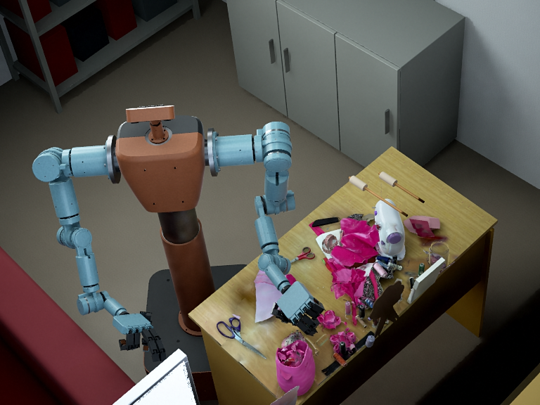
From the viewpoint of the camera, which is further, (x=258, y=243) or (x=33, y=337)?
(x=258, y=243)

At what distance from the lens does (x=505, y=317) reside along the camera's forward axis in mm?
4505

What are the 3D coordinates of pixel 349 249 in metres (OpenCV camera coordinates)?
(0.294, 0.175, 3.856)

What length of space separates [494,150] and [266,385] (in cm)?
204.4

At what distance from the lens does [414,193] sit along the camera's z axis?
13.237 ft

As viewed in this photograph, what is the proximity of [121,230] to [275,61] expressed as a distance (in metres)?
1.110

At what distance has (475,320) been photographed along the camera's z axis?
4.382 meters

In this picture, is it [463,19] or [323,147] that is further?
[323,147]

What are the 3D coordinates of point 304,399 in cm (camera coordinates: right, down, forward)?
(11.6, 65.9, 349.5)

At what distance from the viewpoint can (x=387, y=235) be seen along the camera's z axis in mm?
3721

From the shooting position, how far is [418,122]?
188.51 inches

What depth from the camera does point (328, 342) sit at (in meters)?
3.626

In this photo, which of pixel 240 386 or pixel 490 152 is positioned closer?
pixel 240 386

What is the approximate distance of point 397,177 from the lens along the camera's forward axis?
13.430 feet

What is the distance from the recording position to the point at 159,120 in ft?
11.285

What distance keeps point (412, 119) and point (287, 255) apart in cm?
116.9

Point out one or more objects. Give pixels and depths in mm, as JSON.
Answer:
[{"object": "black dotted fabric", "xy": [368, 285], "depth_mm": 3734}, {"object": "pink basket", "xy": [298, 374], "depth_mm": 3433}]

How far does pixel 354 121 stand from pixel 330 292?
1351 mm
